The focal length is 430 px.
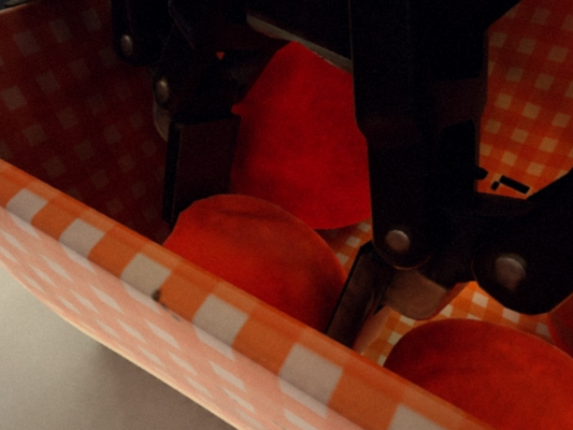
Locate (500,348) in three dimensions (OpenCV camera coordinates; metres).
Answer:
(0.044, 0.027, 0.088)

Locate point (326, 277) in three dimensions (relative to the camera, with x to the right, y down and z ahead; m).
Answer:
(0.010, 0.016, 0.108)

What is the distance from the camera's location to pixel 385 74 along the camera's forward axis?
67 mm

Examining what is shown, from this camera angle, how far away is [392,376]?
0.04 meters

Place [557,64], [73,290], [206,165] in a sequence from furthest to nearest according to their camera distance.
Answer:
[557,64] > [206,165] > [73,290]

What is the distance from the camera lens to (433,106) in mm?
70

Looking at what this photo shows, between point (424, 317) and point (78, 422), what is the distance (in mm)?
112

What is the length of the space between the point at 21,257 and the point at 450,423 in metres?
0.07

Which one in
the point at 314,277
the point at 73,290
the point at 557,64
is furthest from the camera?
the point at 557,64

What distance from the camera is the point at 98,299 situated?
0.06 meters

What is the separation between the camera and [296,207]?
14.5 centimetres

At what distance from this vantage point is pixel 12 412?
13.5cm

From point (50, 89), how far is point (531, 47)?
0.16 meters

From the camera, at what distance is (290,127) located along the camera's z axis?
0.13 metres

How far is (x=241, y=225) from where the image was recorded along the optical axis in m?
0.11

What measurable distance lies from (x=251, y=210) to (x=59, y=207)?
64 mm

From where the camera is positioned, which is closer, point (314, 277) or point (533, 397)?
point (533, 397)

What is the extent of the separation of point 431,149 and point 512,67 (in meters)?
0.12

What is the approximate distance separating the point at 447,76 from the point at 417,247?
0.04 m

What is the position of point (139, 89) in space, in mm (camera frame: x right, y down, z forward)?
(-49, -42, 144)

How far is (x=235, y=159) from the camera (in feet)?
0.49

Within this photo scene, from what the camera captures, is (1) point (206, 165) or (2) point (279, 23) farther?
(1) point (206, 165)

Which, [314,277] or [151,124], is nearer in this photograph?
[314,277]
